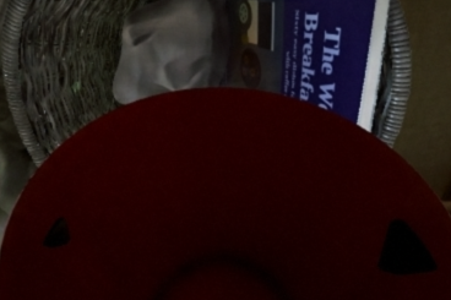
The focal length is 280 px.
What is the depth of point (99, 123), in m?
0.07
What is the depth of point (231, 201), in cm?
11.4
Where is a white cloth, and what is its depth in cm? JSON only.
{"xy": [173, 52], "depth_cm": 29.7}
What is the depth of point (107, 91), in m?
0.31
